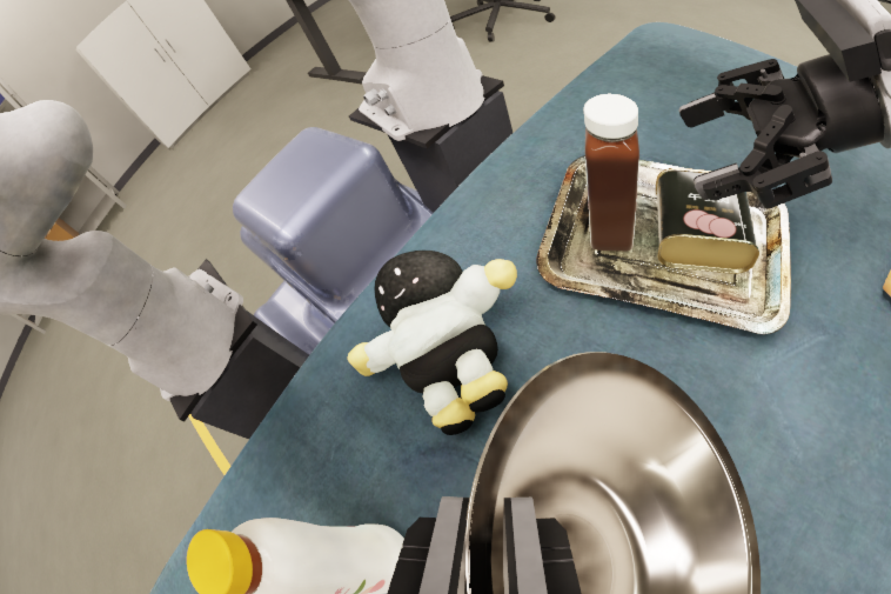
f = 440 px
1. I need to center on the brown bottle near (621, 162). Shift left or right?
Should be right.
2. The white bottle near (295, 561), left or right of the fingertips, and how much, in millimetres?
From here, 110 mm left.
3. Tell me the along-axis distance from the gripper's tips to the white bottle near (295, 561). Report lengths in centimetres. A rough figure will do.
I'd say 9 cm.
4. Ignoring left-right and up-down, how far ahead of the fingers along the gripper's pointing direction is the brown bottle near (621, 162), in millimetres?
Around 261 mm to go.
